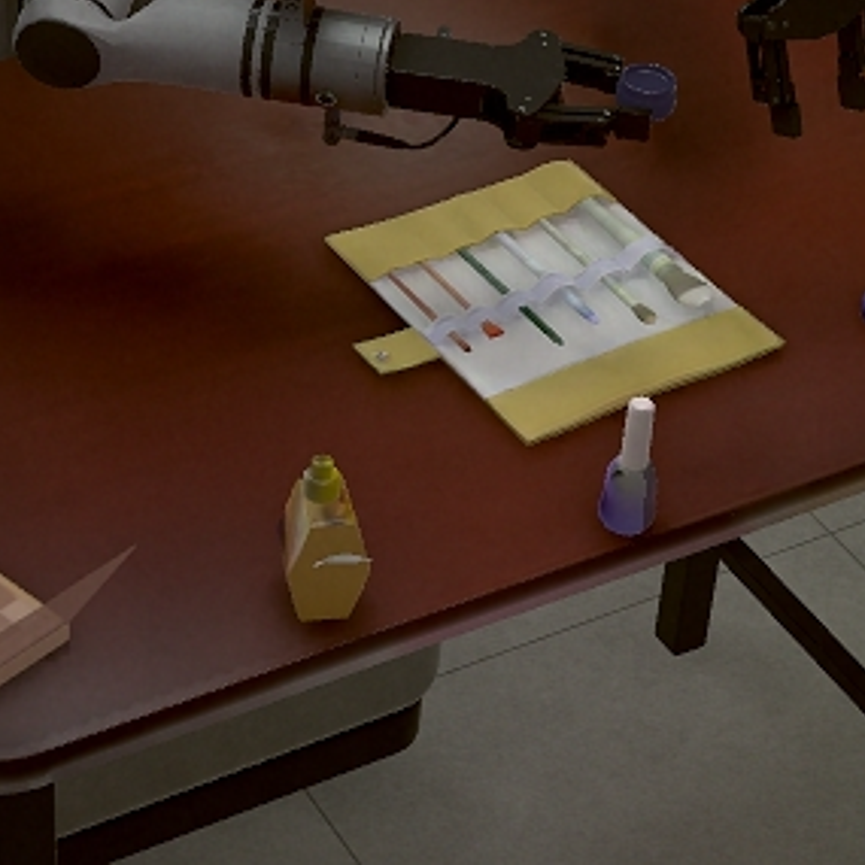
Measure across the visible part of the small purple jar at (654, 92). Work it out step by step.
Actual size ≈ 3.4 cm
Opposite edges: (616, 92), (676, 92)
Size in pixels = 676 - 616 = 60 px
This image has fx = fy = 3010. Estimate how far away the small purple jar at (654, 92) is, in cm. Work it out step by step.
Depth = focal length * actual size / size in pixels = 3010 * 3.4 / 60 = 170.6 cm
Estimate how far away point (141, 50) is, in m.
1.713
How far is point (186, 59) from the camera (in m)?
1.712
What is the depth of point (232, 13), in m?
1.710
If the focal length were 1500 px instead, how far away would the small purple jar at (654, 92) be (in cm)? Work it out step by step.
Depth = focal length * actual size / size in pixels = 1500 * 3.4 / 60 = 85.0 cm
